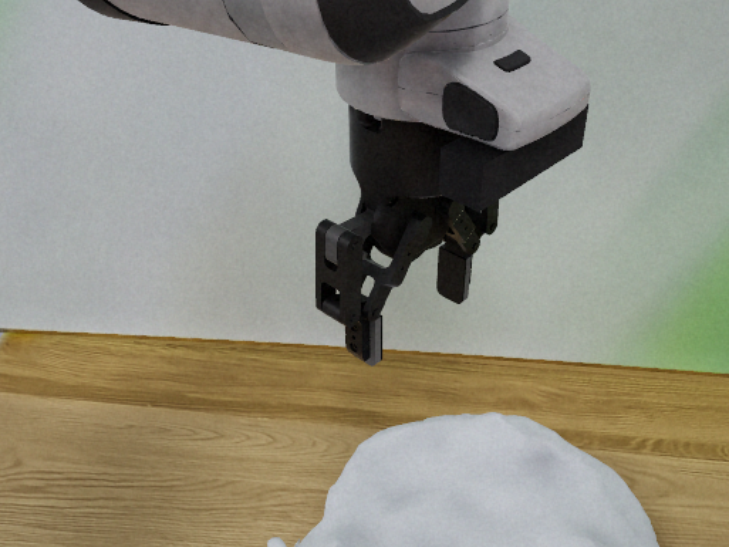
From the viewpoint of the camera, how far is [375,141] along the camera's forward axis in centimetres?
44.4

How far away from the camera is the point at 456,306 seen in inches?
32.09

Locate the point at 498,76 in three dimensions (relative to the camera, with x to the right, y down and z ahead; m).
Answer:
(0.062, -0.092, 0.397)

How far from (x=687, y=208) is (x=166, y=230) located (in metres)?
0.465

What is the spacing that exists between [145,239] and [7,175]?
0.133m

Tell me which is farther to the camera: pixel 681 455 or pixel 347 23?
pixel 681 455

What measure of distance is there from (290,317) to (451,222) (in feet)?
1.207

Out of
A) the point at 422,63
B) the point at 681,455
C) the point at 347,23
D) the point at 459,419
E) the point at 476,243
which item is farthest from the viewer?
the point at 681,455

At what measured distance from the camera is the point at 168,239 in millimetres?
805

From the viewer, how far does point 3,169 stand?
2.554 feet

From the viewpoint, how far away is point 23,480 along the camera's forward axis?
729 millimetres

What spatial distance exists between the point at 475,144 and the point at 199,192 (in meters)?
0.419

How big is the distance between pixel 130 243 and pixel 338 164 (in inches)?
8.69

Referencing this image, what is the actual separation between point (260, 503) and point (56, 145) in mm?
359

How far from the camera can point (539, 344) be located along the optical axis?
2.722 ft

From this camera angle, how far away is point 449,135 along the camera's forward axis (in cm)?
43.7

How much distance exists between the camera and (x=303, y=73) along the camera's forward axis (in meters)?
0.699

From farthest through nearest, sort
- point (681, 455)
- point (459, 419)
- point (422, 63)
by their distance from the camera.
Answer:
point (681, 455) → point (459, 419) → point (422, 63)

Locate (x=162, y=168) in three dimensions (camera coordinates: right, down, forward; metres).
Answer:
(-0.179, -0.093, 0.763)

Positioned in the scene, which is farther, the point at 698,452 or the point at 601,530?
the point at 698,452

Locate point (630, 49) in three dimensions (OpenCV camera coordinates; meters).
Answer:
(0.205, -0.173, 0.658)

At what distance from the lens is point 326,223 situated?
46.1cm

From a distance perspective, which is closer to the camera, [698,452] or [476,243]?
[476,243]
